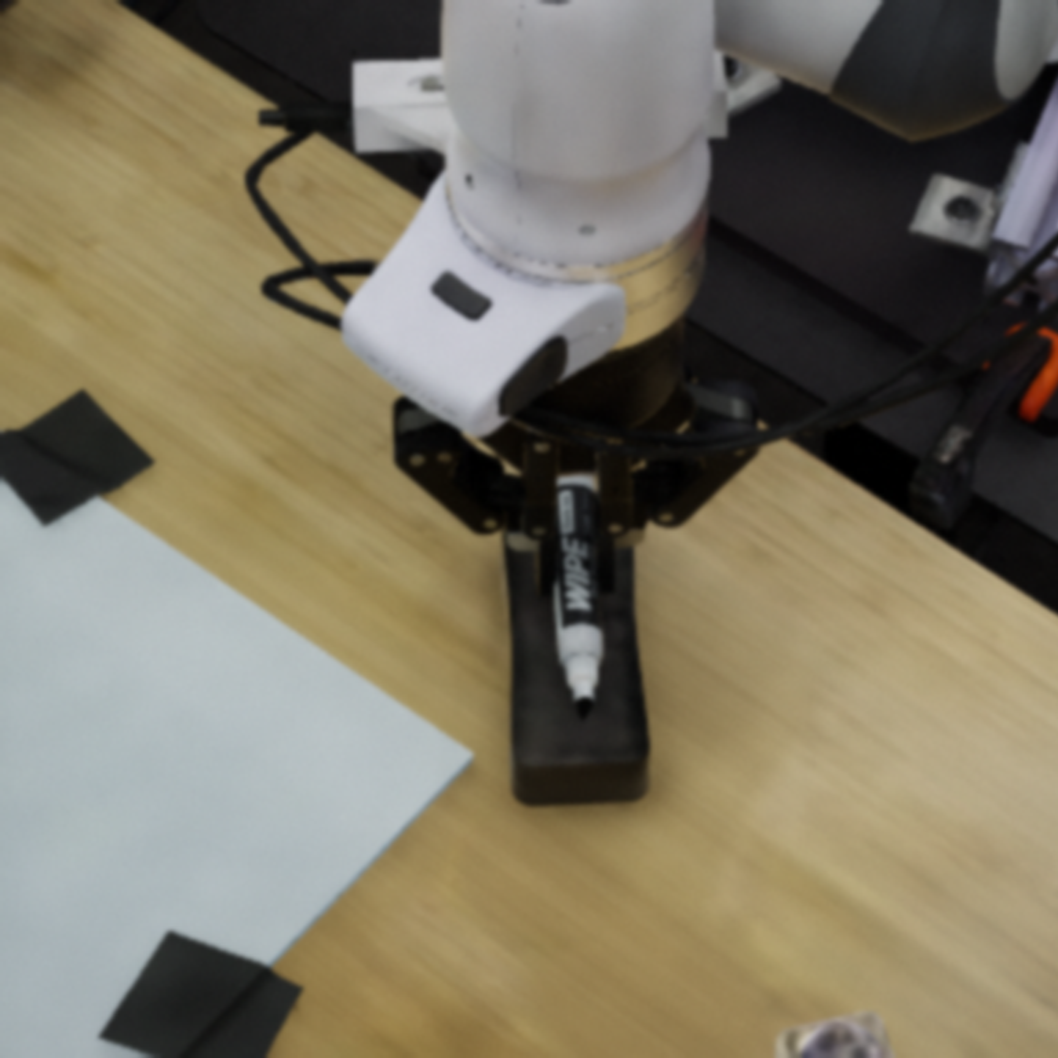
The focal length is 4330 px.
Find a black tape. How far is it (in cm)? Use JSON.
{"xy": [177, 984], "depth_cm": 157.5}
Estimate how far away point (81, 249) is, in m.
1.784
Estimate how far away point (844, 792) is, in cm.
164.0
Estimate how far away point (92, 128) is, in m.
1.823
